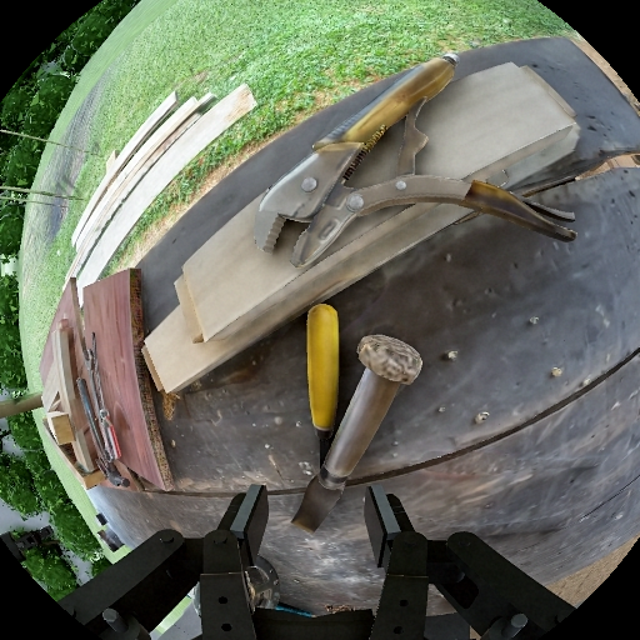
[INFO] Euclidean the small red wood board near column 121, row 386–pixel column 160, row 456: 124 mm.
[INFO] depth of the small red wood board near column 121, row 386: 324 mm.
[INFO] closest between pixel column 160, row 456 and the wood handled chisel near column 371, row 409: The wood handled chisel near column 371, row 409.
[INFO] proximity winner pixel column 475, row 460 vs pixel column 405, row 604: Pixel column 405, row 604.
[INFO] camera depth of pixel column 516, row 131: 121 mm.
